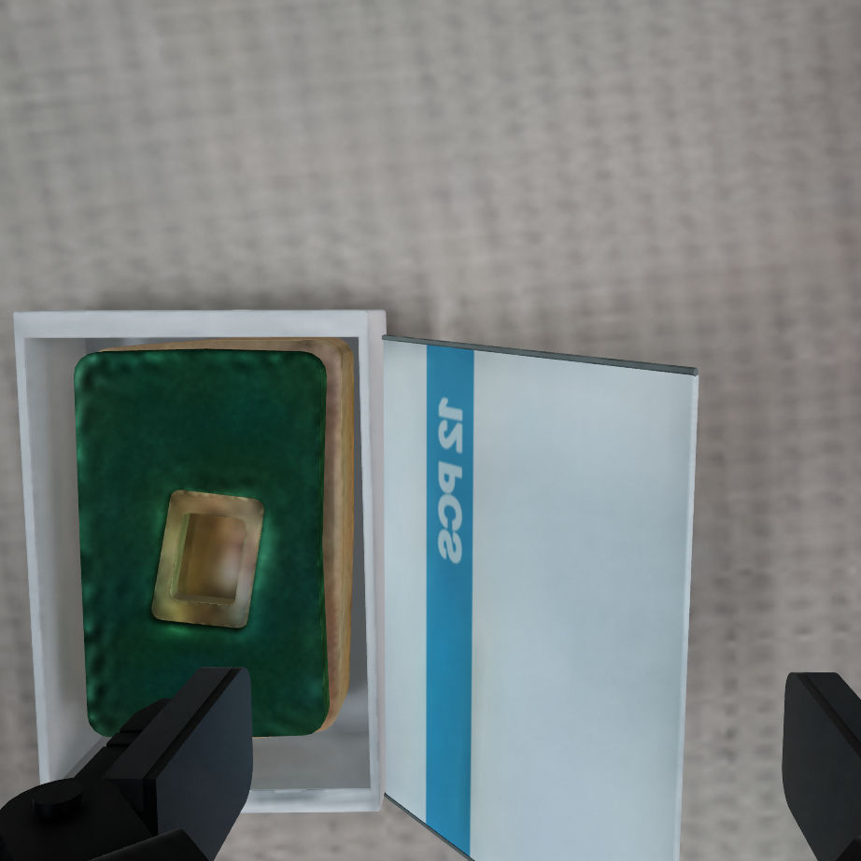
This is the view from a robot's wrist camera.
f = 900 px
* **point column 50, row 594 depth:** 9.5 inches
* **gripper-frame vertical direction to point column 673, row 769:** down
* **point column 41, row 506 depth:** 9.3 inches
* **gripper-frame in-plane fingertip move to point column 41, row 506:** 4.9 inches left, then 0.6 inches up
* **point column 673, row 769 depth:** 6.5 inches
